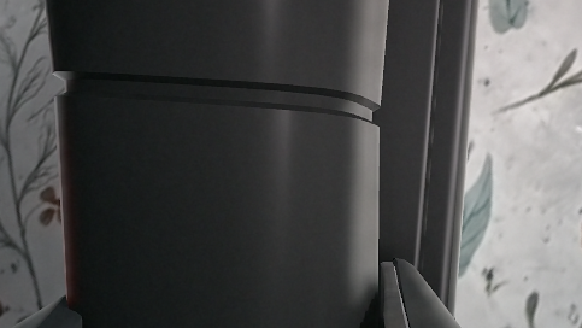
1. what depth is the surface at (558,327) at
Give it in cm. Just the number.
23.3
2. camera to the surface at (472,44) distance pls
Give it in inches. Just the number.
4.9
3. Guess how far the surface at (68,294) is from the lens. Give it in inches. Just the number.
3.6
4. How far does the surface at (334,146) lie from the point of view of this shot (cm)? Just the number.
8.3
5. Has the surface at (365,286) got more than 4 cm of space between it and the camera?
yes
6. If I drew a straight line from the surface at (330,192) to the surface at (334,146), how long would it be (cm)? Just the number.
0.4
